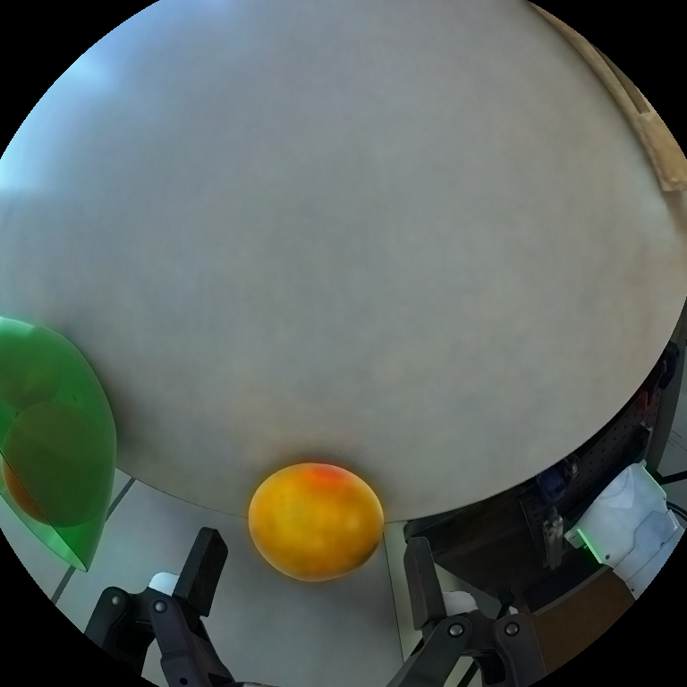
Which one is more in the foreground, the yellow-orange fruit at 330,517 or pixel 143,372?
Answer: the yellow-orange fruit at 330,517
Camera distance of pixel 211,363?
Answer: about 11.1 cm
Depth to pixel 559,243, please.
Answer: about 9.6 cm
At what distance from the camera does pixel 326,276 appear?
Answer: about 10.1 cm
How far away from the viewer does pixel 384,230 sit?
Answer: about 9.6 cm
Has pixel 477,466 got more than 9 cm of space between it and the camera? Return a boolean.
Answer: true
